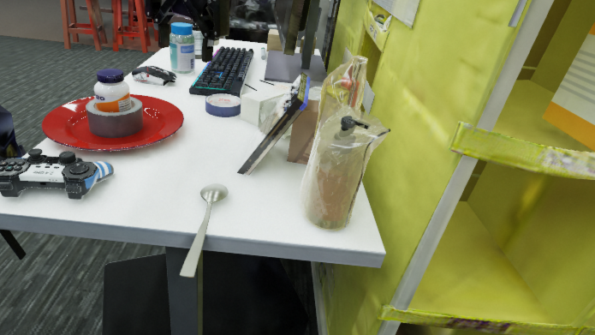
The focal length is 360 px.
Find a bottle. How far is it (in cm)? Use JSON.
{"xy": [351, 155], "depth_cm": 44.1}
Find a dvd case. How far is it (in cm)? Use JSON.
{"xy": [298, 92], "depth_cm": 56.1}
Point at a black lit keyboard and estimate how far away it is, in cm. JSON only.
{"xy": [228, 81], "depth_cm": 94.1}
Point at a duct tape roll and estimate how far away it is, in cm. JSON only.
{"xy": [127, 124], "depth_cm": 68.2}
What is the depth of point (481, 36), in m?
0.37
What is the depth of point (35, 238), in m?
1.42
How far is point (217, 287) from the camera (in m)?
1.12
